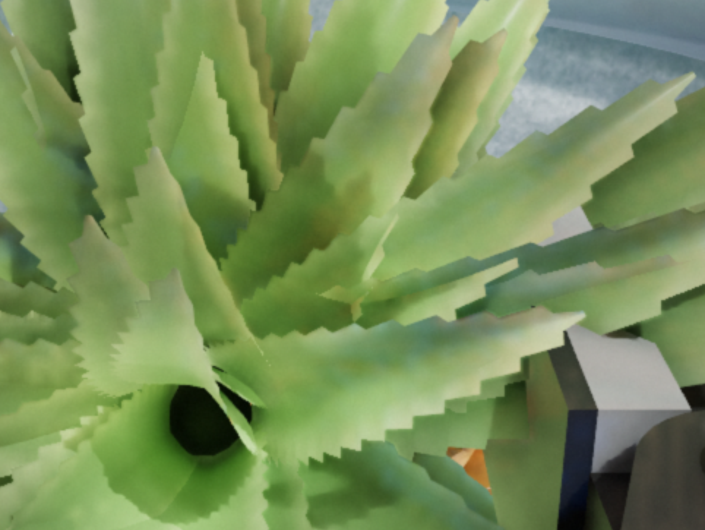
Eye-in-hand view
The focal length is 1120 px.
distance camera to the point at (44, 504):
7 centimetres.
the point at (455, 196) distance from lens:
7 centimetres.
the point at (34, 8) depth:
9 centimetres.
